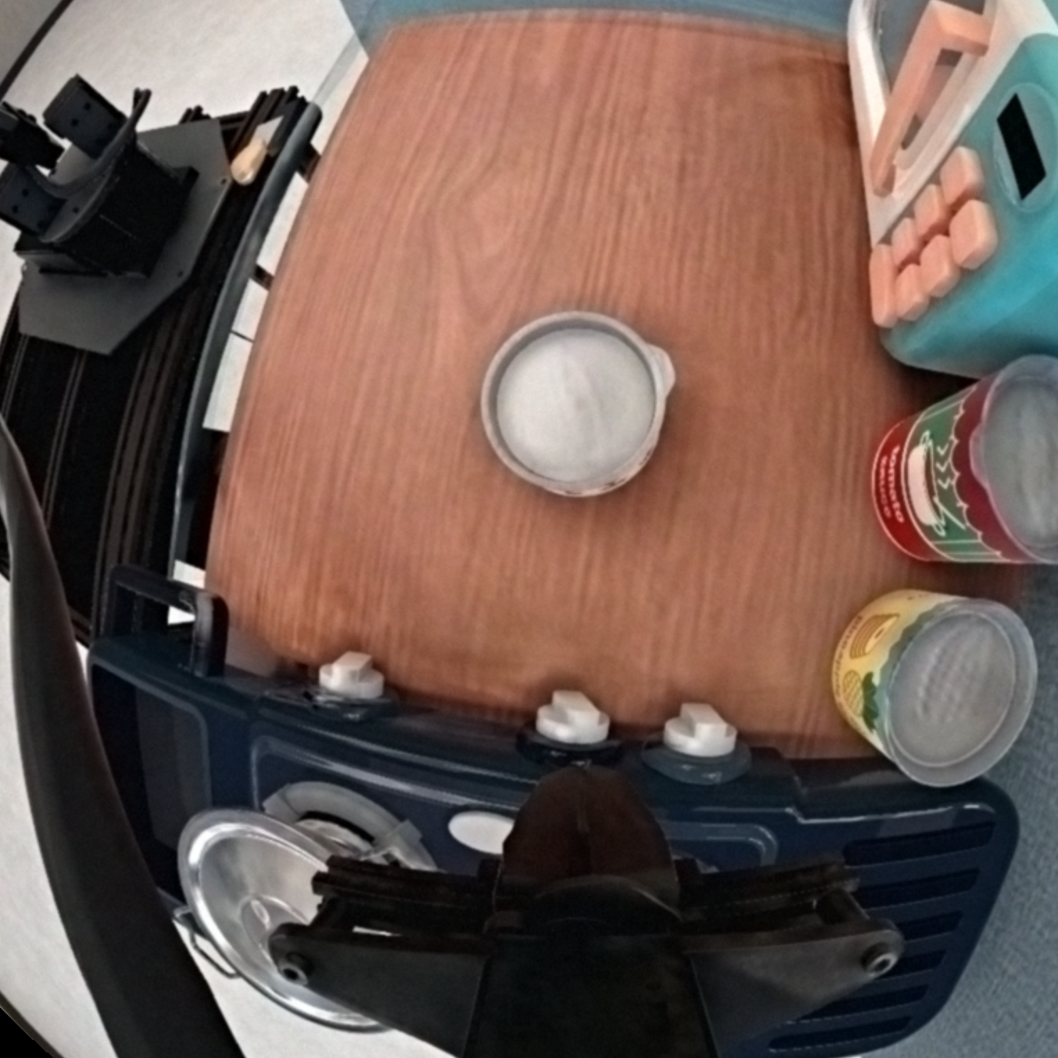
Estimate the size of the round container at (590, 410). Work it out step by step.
Physical span ~ 6.7 cm
Edges: (544, 488), (602, 314)
Span in the image = sqrt((602 - 544)**2 + (488 - 314)**2) = 183 px
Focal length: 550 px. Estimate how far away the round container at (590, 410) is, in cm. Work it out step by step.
Distance from the camera = focal length * physical span / span in the image = 550 * 6.7 / 183 = 20.1 cm
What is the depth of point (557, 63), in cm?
26.1
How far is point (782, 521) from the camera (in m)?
0.211
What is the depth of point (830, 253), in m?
0.226
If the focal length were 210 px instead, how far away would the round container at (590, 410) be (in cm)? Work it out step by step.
Distance from the camera = focal length * physical span / span in the image = 210 * 6.7 / 183 = 7.7 cm
